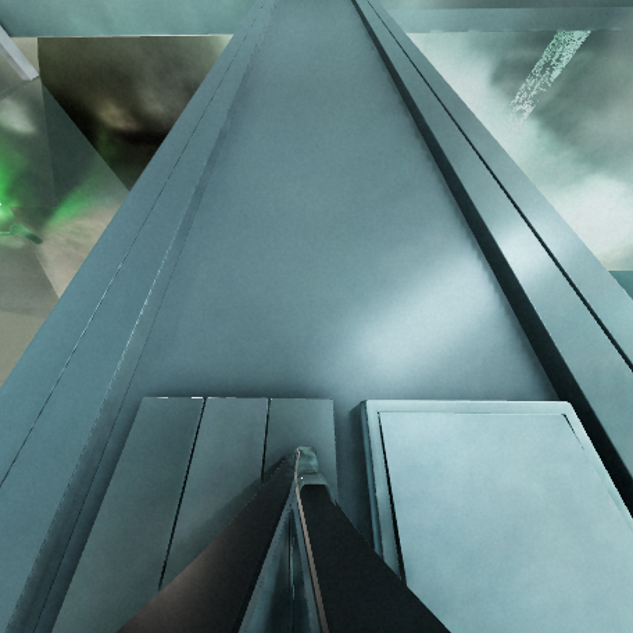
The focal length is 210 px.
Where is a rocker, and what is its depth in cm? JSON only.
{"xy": [89, 608], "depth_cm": 6.3}
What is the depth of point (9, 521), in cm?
7.3
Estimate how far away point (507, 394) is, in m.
0.100
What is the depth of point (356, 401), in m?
0.100
